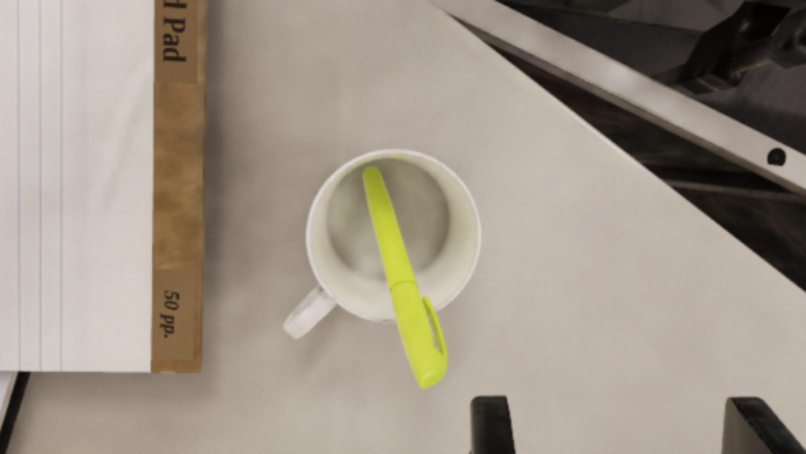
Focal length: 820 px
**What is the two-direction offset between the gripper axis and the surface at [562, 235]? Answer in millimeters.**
The gripper should go 20 millimeters right and 16 millimeters down.

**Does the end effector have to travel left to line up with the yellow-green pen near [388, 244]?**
yes

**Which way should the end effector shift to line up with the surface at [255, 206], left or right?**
My answer: left.

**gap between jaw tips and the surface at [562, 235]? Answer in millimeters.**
Estimated at 268 millimeters.

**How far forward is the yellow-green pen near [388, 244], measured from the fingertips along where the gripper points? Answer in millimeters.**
197 millimeters in the pointing direction.

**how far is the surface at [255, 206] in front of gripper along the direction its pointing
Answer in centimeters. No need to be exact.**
About 25 centimeters.

